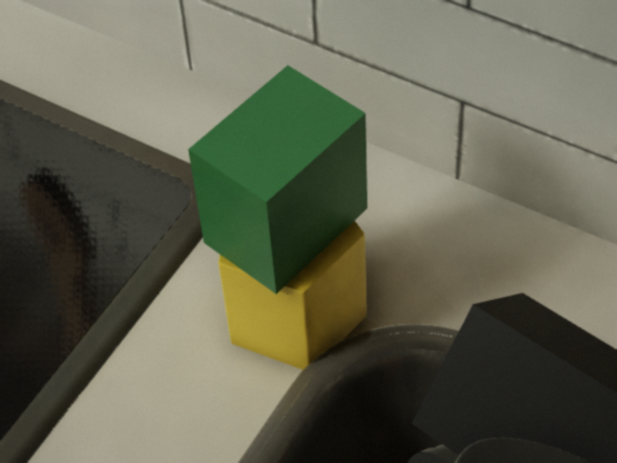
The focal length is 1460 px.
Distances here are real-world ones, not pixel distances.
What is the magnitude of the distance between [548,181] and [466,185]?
3.0cm

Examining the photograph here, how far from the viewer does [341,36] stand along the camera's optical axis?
1.421ft

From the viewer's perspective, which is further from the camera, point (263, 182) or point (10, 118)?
point (10, 118)

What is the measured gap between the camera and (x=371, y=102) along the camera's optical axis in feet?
1.473

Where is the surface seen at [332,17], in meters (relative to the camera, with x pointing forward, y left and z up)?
(0.429, -0.007, 0.063)

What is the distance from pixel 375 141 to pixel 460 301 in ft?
0.213

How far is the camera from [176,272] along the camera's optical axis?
17.22 inches

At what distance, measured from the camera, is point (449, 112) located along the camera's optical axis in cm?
43.3

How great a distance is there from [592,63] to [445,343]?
0.288 feet

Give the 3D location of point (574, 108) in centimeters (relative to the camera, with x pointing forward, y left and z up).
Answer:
(40.3, -7.3, 3.4)

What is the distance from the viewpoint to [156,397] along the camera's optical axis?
411 millimetres

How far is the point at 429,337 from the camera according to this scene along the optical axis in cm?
41.2

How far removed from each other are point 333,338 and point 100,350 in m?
0.067

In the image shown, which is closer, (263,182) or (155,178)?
(263,182)

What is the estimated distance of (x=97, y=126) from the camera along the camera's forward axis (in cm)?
47.0

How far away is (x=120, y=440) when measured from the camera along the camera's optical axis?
40.4 centimetres

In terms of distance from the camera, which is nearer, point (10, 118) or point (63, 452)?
point (63, 452)

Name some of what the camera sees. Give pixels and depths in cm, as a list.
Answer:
- green block [269,191]: 35.3 cm
- yellow block [292,330]: 39.9 cm
